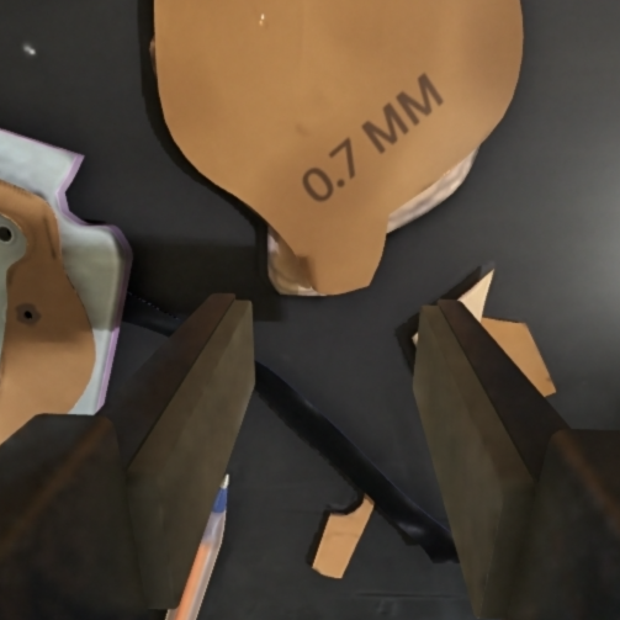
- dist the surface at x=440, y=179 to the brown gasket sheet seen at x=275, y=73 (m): 0.042
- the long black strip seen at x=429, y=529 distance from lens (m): 0.131
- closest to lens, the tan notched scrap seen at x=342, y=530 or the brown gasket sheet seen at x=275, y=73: brown gasket sheet
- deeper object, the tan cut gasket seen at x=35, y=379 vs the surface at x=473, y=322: tan cut gasket seen at x=35, y=379
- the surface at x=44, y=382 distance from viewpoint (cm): 11.9
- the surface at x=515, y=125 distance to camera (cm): 10.7
